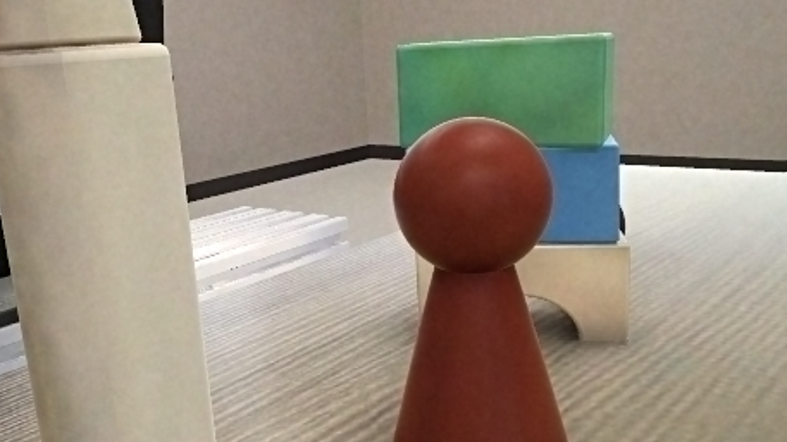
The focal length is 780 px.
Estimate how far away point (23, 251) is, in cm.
11.9
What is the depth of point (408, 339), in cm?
23.7
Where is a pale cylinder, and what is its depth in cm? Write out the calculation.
Pixel: (128, 362)
Edge pixels: (18, 320), (197, 299)
Span in pixels = sqrt((197 - 18)^2 + (320 - 299)^2) = 180 px
Physical span ≈ 2.8 cm
Depth = focal length * physical span / span in pixels = 780 * 2.8 / 180 = 12.1 cm
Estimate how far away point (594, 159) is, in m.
0.212
